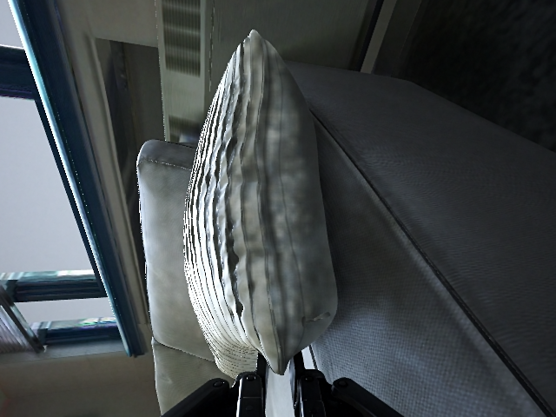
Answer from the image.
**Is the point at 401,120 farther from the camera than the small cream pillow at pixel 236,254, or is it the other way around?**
The point at 401,120

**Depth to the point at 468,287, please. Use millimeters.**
Around 166 mm

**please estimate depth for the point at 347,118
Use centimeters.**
Around 37.0 cm

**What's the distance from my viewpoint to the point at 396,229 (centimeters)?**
Around 21.3 cm

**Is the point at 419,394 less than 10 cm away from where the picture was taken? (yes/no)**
No

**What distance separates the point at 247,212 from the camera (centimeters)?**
Around 21.6 cm

